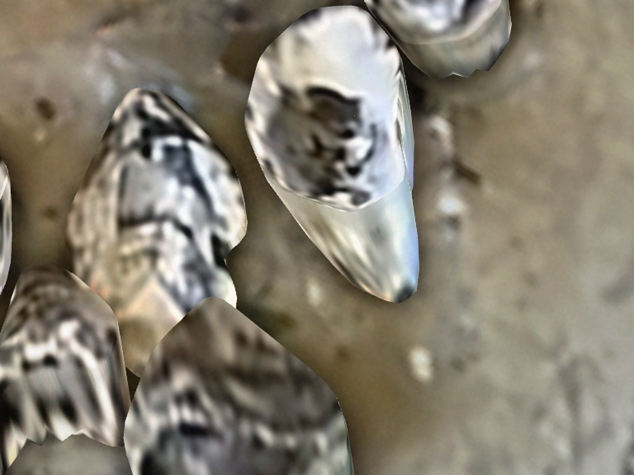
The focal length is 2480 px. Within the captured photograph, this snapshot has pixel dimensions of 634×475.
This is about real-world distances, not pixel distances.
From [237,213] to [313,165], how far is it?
2.2cm

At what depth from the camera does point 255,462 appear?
57.8 cm

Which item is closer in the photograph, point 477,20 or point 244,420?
point 244,420

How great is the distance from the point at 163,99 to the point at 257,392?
0.277ft

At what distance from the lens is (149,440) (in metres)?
0.58

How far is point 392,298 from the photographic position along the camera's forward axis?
605 millimetres

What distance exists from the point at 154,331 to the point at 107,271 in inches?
0.77

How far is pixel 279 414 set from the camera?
1.893ft

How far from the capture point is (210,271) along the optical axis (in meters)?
0.60

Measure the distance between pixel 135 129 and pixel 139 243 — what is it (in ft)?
0.10

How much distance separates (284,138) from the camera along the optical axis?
0.60 meters

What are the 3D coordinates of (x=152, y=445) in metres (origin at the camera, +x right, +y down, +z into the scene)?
(-0.039, 0.049, 0.583)

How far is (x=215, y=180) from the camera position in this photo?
60.9 cm

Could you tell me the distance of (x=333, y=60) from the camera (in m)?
0.61

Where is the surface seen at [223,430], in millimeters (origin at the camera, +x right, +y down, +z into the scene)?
(-22, 45, 580)
